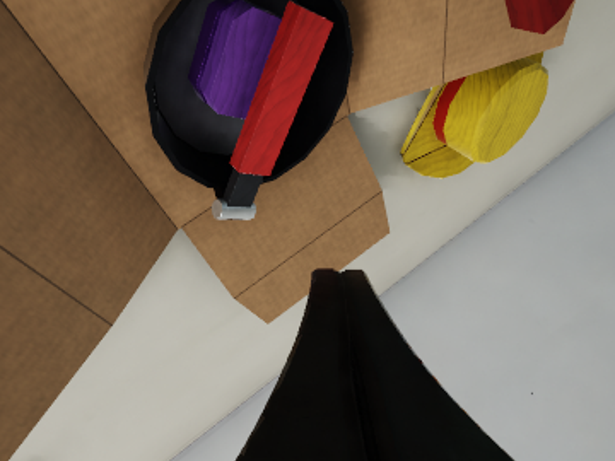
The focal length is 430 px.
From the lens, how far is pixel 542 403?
1.235 ft

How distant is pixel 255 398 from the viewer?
16.98 inches

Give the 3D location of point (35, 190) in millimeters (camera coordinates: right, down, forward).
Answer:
(-104, -15, 163)

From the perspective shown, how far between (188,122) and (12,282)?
3.92 inches

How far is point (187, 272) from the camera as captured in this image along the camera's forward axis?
0.27 m

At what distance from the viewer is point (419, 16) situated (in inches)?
9.06

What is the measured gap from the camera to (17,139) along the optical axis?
0.505ft

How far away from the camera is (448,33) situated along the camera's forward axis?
0.24m

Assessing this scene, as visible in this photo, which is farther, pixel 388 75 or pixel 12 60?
pixel 388 75

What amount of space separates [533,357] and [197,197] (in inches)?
13.55

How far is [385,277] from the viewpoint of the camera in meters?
0.45

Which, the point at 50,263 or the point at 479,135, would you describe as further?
the point at 479,135

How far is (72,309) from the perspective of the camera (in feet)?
0.62

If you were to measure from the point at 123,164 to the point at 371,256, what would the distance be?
0.843ft

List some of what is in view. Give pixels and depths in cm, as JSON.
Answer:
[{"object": "pan", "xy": [197, 140], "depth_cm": 21.2}]

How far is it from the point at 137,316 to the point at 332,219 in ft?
0.45

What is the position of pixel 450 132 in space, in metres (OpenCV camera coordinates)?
(0.101, -0.070, 0.314)

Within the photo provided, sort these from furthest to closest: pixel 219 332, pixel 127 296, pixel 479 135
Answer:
pixel 219 332 → pixel 479 135 → pixel 127 296
